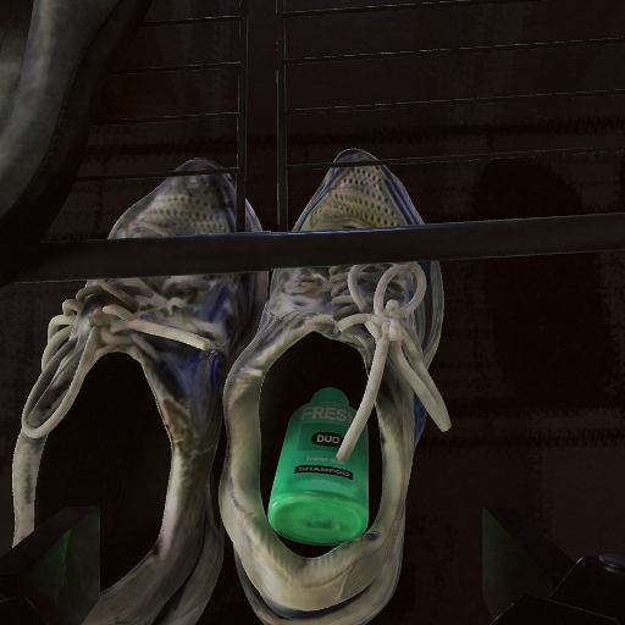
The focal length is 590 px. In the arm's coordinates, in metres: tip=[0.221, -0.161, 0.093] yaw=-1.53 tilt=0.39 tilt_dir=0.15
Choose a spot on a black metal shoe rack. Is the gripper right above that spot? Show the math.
Black metal shoe rack: at (436, 244)
Spot straight below the gripper: (310, 540)
Offset right in the image ≈ 0.050 m
Offset up in the image ≈ 0.104 m
Image right, in the arm's axes = (cos(yaw), sin(yaw)) = (cos(-1.53), sin(-1.53)) = (0.041, -0.999)
Image up, in the arm's axes = (-sin(yaw), cos(yaw)) = (0.999, 0.041)
Move = offset right × image right + offset up × image up = 0.050 × (0.041, -0.999) + 0.104 × (0.999, 0.041) = (0.106, -0.046) m
Goal = tip + move = (0.221, -0.161) + (0.106, -0.046) = (0.327, -0.207) m
Distance to move = √(0.106² + (-0.046)²) = 0.116 m
Lined up (within 0.02 m)? 0.116 ≥ 0.02, so no
